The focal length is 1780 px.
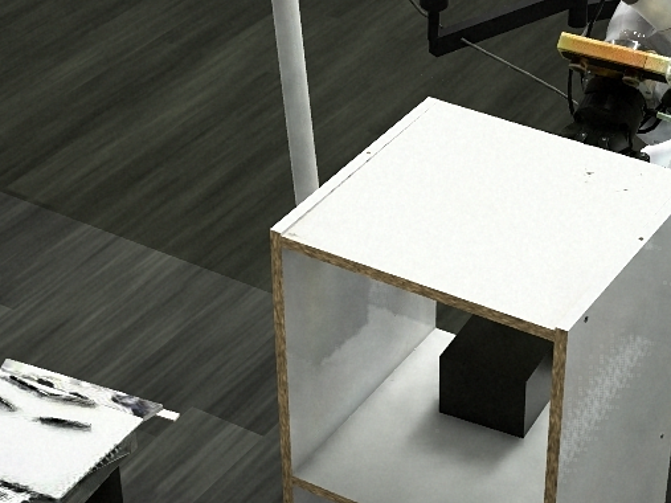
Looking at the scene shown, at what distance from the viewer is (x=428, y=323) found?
2.015m

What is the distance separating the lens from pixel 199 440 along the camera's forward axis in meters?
3.591

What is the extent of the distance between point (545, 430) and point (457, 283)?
34.7 cm

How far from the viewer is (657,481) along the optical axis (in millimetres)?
1917

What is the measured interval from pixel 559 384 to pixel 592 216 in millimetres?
197

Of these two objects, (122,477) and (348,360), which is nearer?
(348,360)

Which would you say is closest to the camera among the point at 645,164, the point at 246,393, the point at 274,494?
the point at 645,164

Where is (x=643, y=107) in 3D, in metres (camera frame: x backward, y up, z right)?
(-1.998, 0.162, 0.348)

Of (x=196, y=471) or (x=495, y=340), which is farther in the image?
(x=196, y=471)

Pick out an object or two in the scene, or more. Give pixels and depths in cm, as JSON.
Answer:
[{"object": "small black box", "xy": [483, 400], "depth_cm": 187.1}, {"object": "white shelf cabinet", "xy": [491, 498], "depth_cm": 179.7}]

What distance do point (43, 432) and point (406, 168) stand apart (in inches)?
40.92

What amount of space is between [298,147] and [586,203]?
2.315 ft

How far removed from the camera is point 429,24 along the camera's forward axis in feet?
7.729

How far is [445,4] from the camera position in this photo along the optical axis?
2.330 metres

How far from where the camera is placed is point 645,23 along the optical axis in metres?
2.022

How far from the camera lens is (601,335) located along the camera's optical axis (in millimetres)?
1610

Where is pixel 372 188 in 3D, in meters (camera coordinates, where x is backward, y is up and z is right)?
(-1.730, 0.061, 0.036)

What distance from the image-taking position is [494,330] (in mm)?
1904
